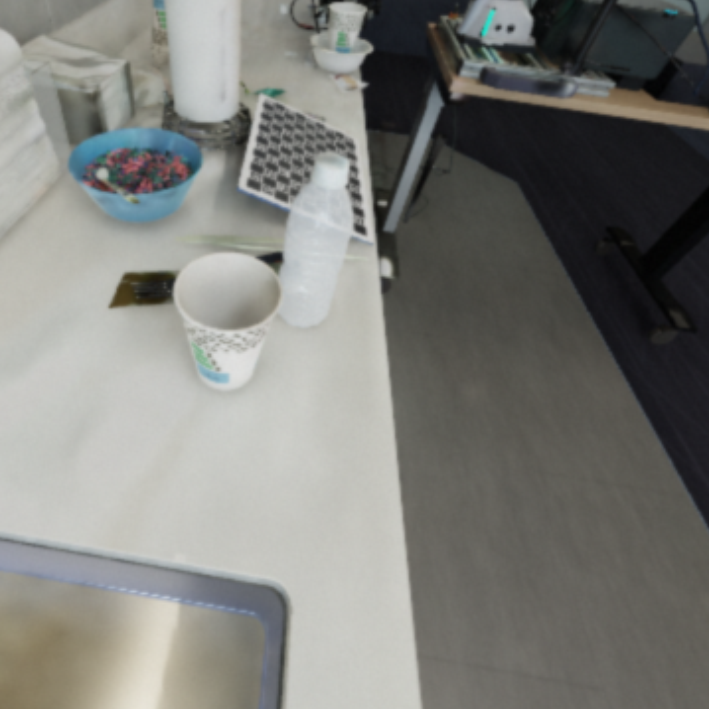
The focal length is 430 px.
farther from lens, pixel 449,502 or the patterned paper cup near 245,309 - pixel 449,502
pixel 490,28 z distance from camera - 46.1 inches
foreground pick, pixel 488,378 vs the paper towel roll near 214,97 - the paper towel roll near 214,97
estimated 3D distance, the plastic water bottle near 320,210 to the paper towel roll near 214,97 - 16.7 inches
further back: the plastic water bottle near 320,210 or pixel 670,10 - pixel 670,10
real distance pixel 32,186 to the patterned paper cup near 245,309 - 14.6 inches
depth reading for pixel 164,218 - 20.4 inches
